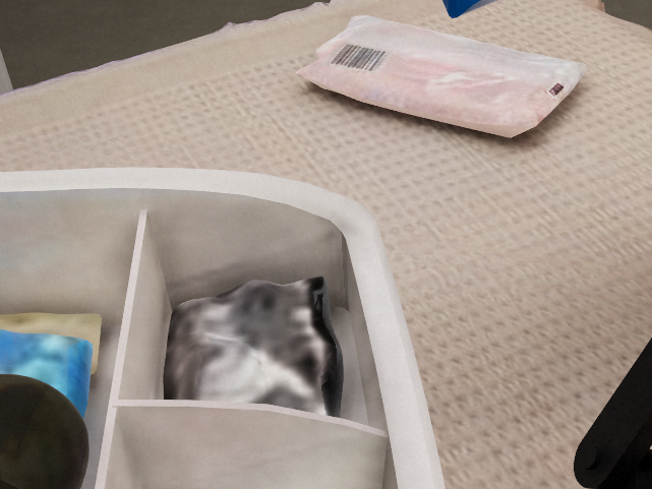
In terms of distance from the camera, does pixel <242, 475> exceed pixel <215, 69>? True or false?
False

In terms of distance from the camera, does pixel <183, 367> exceed pixel <479, 252>? True or false?
False

In terms of distance from the camera, does pixel <451, 380> exceed pixel <415, 96>? True or false?
False

For the log: distance between pixel <451, 380> and pixel <426, 273> (inches)? Round it. Leave out the unit.
3

How far off is pixel <426, 273> from whoever took this picture (inches)? Round it. Leave out the unit.
21

How far do you reckon pixel <242, 475> is from pixel <215, 69> (inches)? Round it. Leave out the unit.
22

